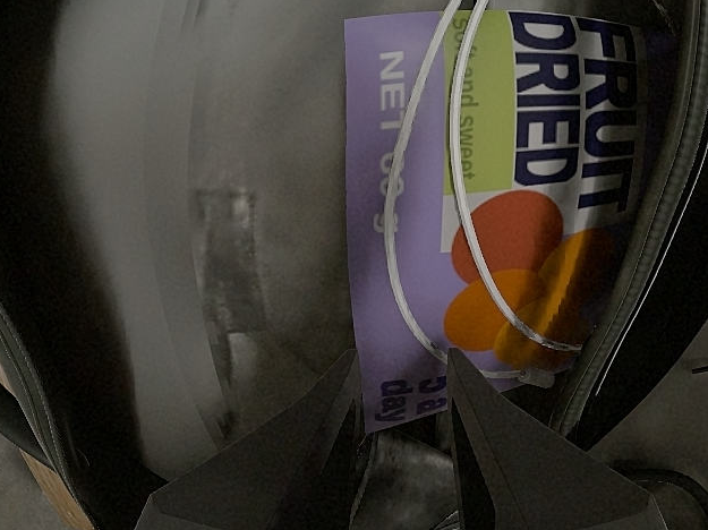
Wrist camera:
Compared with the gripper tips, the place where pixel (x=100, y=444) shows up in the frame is lower.
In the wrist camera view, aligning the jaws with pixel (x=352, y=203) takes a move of 1.4 centimetres to the left and 4.5 centimetres up.
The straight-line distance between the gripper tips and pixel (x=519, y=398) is 10.3 centimetres.
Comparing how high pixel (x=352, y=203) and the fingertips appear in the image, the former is higher.
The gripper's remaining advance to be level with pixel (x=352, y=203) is 1.5 centimetres.
